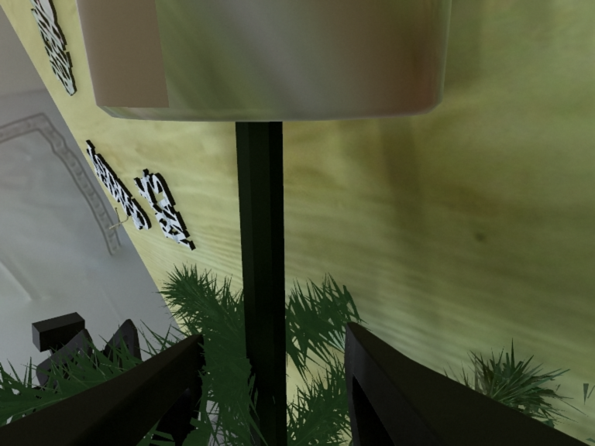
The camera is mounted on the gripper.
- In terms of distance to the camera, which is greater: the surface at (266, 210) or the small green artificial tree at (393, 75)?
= surface at (266, 210)
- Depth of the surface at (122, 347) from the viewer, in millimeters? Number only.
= 117
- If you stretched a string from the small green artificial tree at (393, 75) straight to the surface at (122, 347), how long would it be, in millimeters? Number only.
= 110
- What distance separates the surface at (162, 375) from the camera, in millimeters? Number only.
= 73
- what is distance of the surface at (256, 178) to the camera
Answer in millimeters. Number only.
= 88
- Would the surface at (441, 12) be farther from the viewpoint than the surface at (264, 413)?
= no
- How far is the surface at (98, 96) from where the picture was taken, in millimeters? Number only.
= 63
